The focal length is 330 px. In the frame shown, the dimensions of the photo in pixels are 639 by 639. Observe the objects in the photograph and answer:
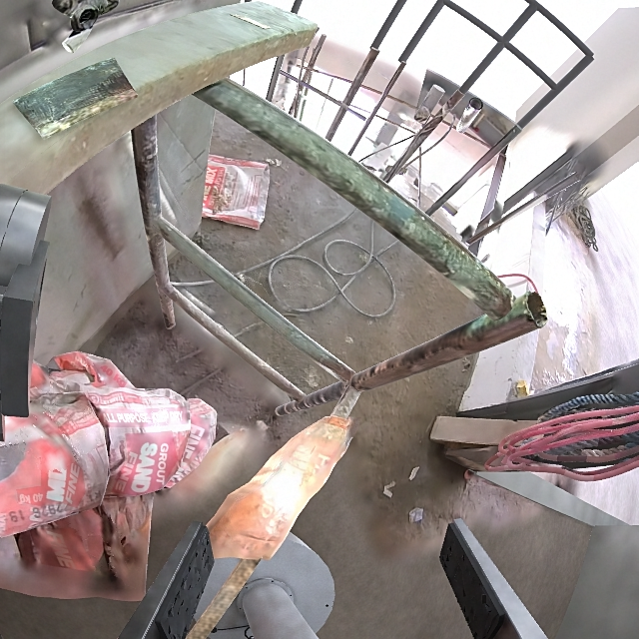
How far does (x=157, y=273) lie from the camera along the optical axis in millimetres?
864

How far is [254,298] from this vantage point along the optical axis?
677 mm

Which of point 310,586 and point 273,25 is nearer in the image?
point 273,25

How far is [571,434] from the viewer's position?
762 millimetres

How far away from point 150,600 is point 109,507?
1.06 metres

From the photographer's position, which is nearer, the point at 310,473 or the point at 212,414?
the point at 310,473

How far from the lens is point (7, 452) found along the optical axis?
421 mm

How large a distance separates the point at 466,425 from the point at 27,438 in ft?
5.36

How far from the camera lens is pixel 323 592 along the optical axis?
89.9 cm

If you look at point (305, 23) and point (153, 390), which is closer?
point (305, 23)

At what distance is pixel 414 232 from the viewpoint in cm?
32.0

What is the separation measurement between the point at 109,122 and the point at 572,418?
1192mm

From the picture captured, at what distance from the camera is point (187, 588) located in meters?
0.08

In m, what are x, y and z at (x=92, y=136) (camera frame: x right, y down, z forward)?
(-0.181, -0.146, 0.193)

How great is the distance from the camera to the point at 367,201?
0.32 metres

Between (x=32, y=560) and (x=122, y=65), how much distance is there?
43.41 inches

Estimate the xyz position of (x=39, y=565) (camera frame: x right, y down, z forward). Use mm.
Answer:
(-756, 664, 485)
